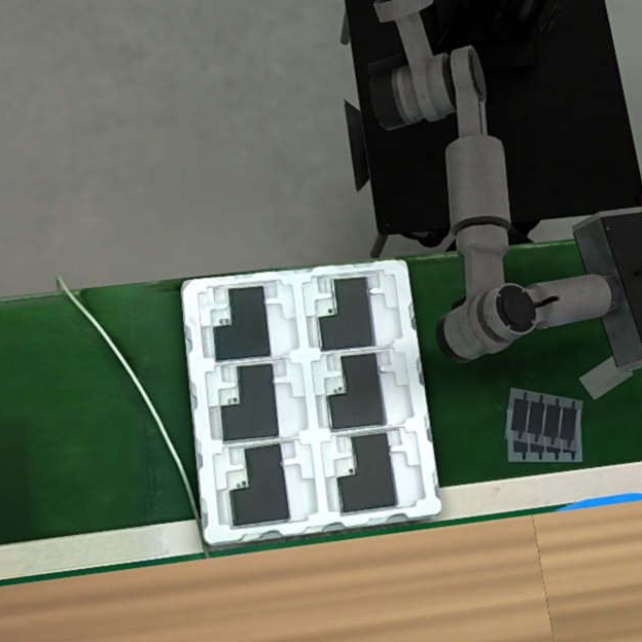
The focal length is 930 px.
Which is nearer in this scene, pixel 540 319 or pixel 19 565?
pixel 540 319

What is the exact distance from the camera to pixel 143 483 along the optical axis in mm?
1127

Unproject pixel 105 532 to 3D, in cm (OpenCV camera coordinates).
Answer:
(-25.6, 25.1, 111.1)

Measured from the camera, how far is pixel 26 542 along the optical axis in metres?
1.104

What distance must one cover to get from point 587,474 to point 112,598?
2.242ft

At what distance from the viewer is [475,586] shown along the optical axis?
699 millimetres

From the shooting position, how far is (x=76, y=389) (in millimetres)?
1149

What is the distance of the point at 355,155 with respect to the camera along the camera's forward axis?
1.882 m

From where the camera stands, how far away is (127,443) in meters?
1.137

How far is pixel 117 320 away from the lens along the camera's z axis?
46.12 inches

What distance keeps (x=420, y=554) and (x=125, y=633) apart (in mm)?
224

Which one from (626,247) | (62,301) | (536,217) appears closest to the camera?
(626,247)

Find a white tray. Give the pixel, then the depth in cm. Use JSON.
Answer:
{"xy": [325, 448], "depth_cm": 112.0}

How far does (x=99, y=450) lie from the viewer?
113.3 cm

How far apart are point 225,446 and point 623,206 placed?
95.7 centimetres

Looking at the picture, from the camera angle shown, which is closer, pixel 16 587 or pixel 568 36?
pixel 16 587

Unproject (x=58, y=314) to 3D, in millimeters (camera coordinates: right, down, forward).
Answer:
(-326, -8, 1169)

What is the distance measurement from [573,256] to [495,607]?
0.643 meters
